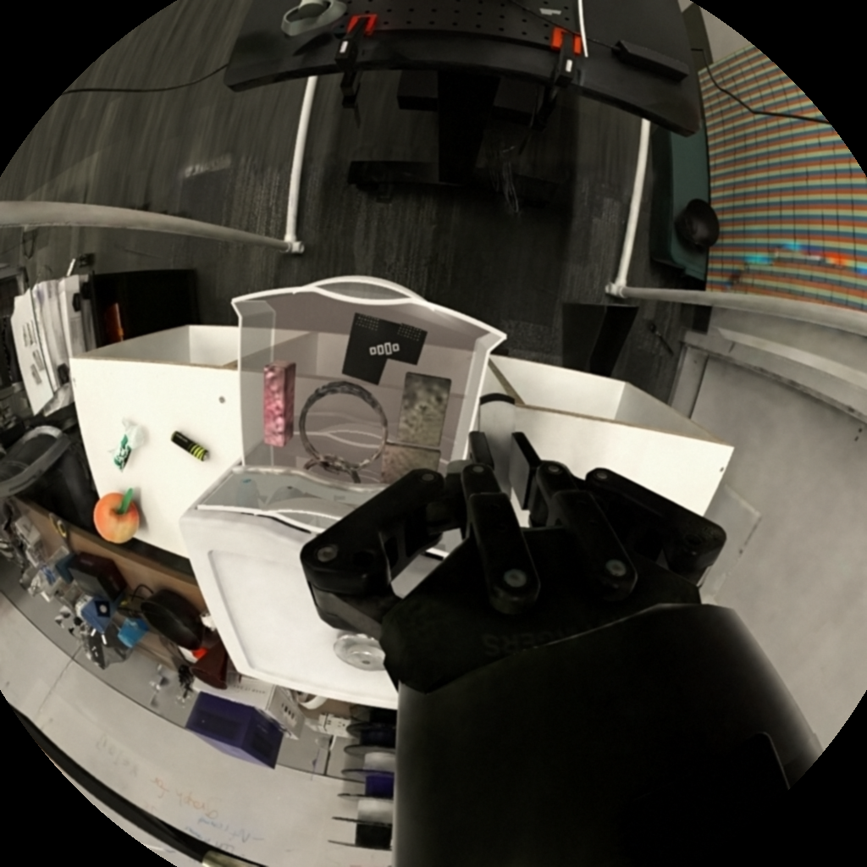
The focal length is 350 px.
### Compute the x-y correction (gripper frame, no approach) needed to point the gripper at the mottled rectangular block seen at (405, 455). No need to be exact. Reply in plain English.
It's 5 cm to the left and 4 cm down.

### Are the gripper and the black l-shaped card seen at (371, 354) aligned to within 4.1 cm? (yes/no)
no

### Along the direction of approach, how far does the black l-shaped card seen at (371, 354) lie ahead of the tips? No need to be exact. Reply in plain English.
Approx. 6 cm.

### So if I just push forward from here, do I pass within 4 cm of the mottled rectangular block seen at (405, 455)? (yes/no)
no

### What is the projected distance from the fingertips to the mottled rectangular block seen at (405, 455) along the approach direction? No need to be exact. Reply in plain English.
Something like 8 cm.

